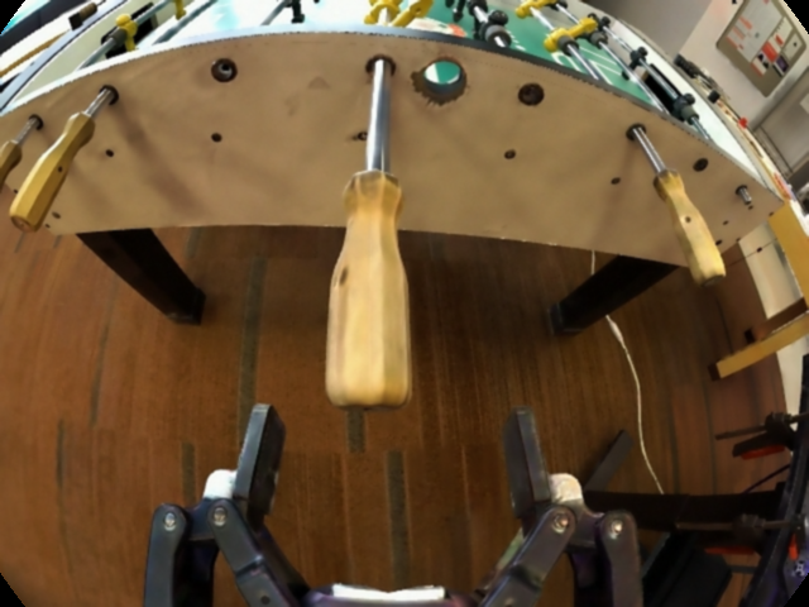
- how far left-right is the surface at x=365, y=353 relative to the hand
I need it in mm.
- 10 millimeters to the left
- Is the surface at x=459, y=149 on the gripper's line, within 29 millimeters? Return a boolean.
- false
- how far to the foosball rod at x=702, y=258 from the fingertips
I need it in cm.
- 29.2 centimeters
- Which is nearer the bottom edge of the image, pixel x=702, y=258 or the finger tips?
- the finger tips
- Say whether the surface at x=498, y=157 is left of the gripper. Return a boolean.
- false
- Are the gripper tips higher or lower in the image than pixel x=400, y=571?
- higher
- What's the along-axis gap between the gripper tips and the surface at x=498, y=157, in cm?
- 30.8 centimeters
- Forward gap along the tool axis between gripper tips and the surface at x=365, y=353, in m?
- 0.011 meters
